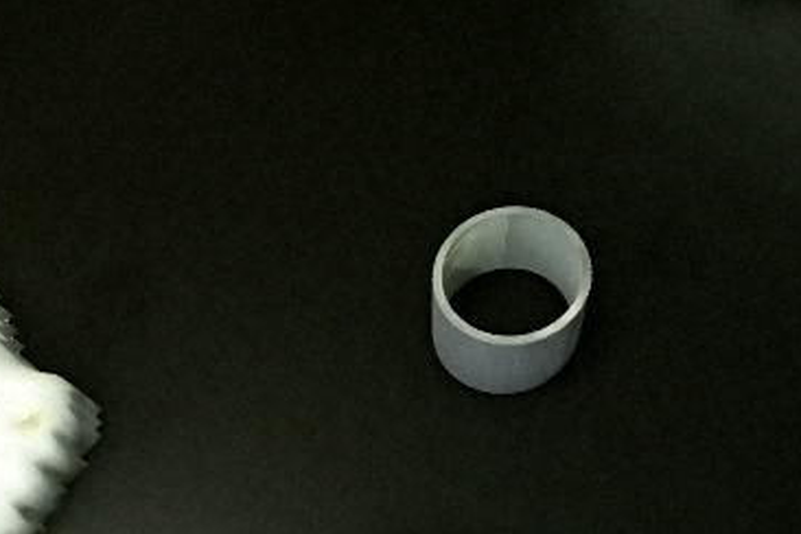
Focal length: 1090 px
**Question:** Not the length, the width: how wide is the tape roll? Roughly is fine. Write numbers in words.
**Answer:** eight centimetres

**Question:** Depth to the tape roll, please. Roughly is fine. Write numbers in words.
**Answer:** fifty-eight centimetres

